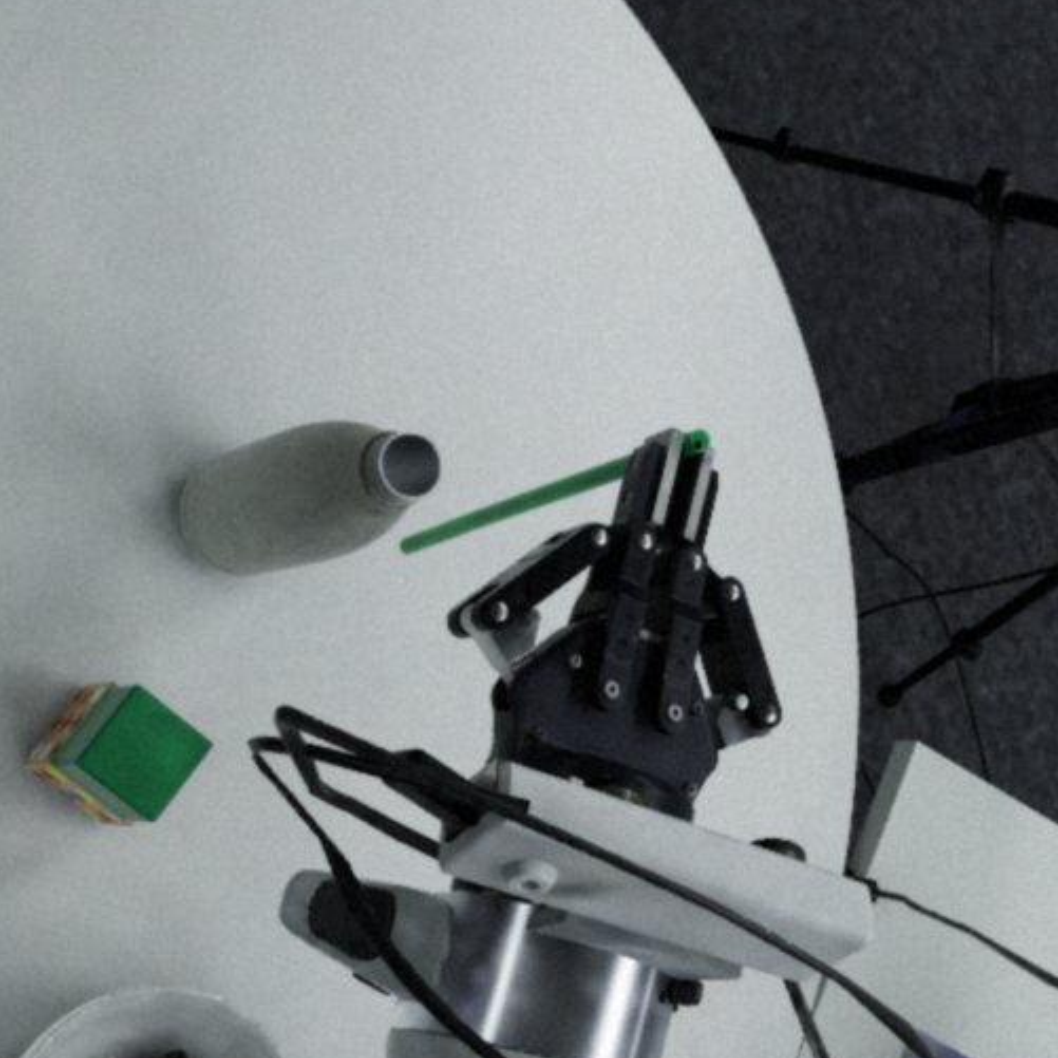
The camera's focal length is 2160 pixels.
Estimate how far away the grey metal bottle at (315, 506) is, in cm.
107.2
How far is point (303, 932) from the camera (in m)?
0.709
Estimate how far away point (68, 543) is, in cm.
115.4
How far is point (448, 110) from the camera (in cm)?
129.1
